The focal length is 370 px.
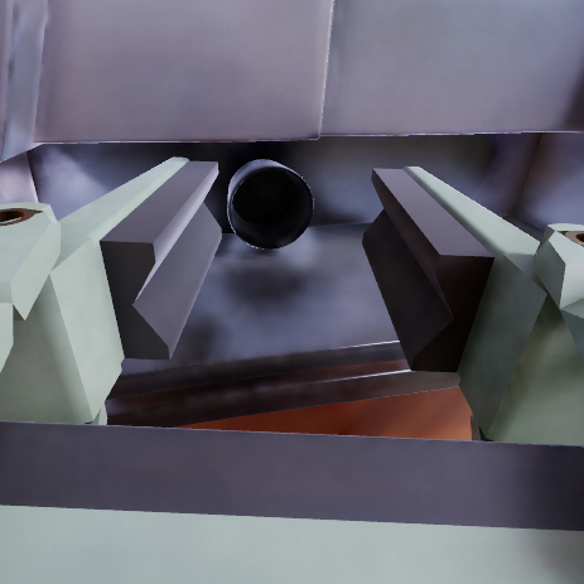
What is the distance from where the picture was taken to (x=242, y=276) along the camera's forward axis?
114 millimetres

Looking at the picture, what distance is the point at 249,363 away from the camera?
0.087 metres

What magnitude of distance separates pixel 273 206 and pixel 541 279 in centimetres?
10.5

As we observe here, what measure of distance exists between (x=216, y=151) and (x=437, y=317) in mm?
98

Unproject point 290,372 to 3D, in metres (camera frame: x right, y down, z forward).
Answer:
(0.000, 0.019, 0.092)

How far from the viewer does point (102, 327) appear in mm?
53

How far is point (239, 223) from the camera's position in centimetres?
12.8

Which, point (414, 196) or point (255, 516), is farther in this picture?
point (414, 196)

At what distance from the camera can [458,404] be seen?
0.853 feet

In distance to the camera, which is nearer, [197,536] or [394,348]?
[197,536]

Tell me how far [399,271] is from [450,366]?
2.2 centimetres

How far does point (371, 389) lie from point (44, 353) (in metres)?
0.072

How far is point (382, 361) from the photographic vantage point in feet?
0.318

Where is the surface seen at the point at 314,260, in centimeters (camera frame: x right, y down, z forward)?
(0.8, -1.1, 12.6)

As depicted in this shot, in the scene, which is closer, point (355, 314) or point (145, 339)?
point (145, 339)

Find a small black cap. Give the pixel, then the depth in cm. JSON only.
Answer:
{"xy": [270, 208], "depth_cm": 13.7}

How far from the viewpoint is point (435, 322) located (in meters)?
0.060

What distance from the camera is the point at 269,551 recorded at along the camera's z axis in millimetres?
19
